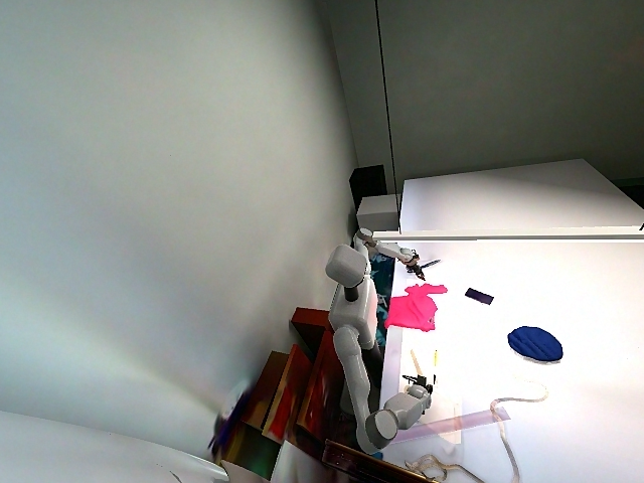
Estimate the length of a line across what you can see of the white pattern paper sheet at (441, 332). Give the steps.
Real span ≈ 92.3 cm
Edge pixels: (435, 420), (446, 280)
Apparent span = √((446 - 435)² + (420 - 280)²) = 140 px
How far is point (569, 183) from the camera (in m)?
2.199
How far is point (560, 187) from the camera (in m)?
2.190
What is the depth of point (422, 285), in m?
1.812
